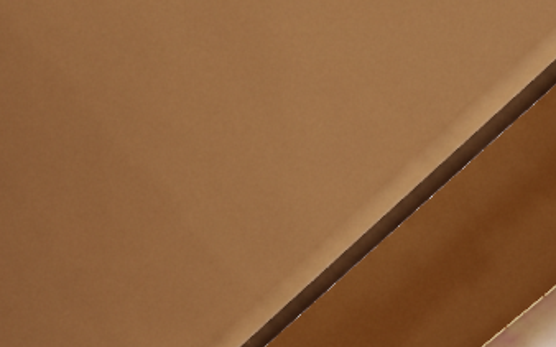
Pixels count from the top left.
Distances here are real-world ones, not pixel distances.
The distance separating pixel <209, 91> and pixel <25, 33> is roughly 3 cm.
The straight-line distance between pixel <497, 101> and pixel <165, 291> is 4 cm.
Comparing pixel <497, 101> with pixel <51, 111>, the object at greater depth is pixel <51, 111>.
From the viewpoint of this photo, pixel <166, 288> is 14 cm away.
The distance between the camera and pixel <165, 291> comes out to 14 cm.
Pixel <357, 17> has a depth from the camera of 14 cm.
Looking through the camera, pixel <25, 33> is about 15 cm away.
